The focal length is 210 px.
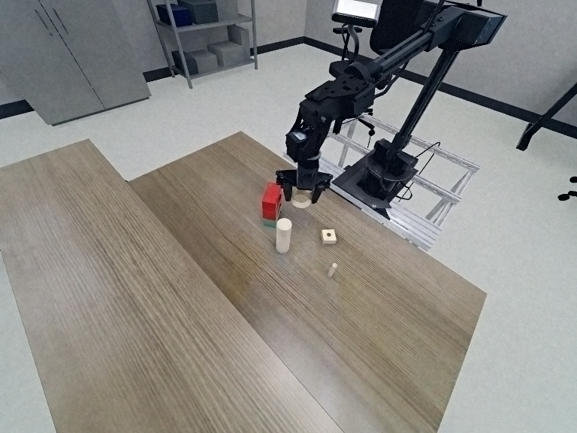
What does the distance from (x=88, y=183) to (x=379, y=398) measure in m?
0.604

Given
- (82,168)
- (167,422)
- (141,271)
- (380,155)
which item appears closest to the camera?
(167,422)

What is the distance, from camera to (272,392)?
0.223 m

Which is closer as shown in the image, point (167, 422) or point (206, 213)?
point (167, 422)

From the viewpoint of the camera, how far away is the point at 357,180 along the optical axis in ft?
2.070

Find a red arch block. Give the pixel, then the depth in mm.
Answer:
[269, 201], 443 mm

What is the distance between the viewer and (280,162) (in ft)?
2.162

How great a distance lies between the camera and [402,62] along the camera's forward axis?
30.2 centimetres

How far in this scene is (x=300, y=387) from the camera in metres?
0.226

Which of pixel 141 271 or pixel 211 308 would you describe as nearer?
pixel 211 308

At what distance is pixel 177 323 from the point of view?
0.256 m

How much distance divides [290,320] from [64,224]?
15.53 inches

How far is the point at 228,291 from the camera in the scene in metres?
0.414

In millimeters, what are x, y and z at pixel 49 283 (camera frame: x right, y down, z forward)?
(-306, 86, 275)

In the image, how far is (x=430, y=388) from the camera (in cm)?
34.1

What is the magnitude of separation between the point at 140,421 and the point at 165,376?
3.6cm

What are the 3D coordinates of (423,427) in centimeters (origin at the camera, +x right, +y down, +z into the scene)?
(19.6, 30.7, 31.2)

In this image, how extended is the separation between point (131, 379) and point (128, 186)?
0.300 m
